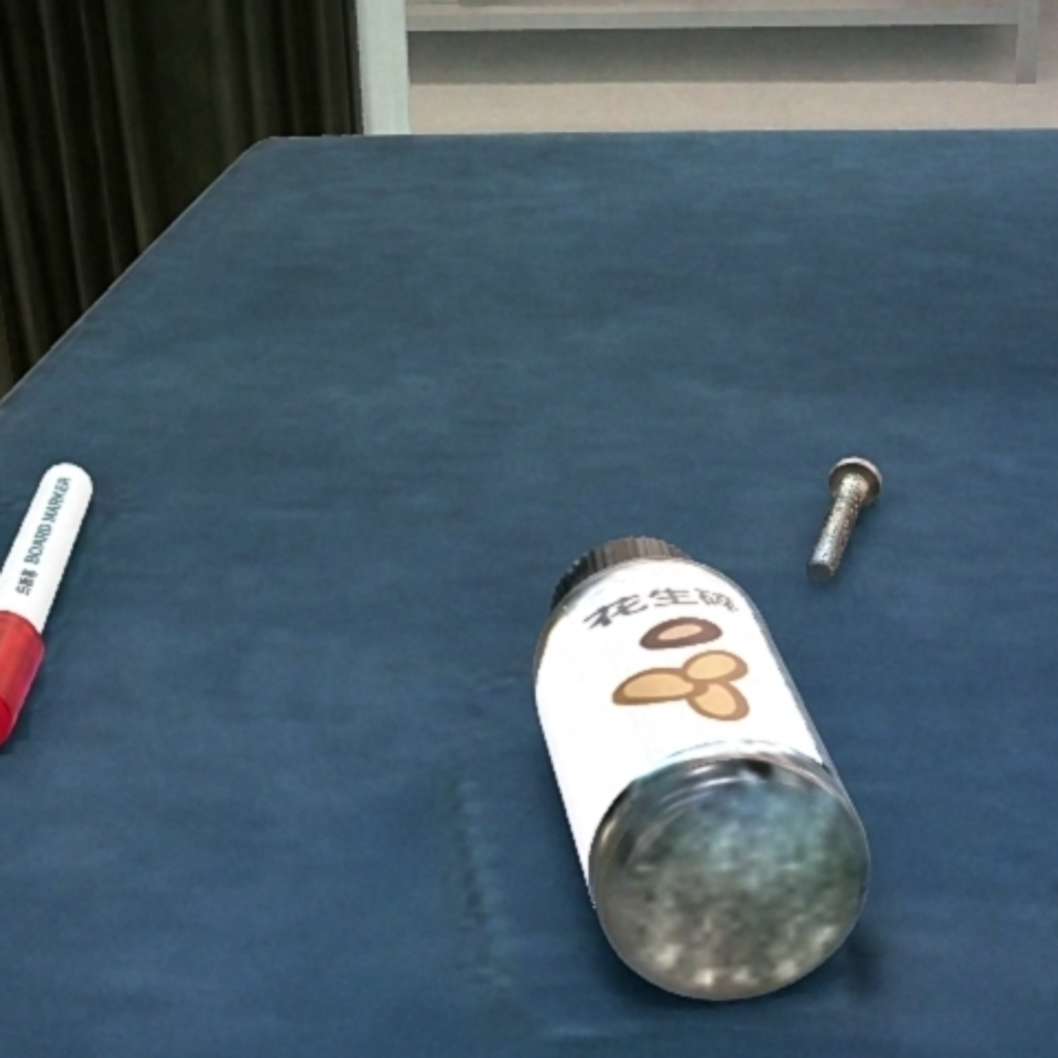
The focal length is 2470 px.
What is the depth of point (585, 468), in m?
0.74
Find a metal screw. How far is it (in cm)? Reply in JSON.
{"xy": [847, 488], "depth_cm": 69.3}
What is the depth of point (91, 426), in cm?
79.5
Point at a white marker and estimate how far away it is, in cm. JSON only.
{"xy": [25, 580], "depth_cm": 66.0}
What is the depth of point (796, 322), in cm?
83.6
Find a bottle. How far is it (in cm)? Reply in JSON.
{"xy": [668, 699], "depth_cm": 50.8}
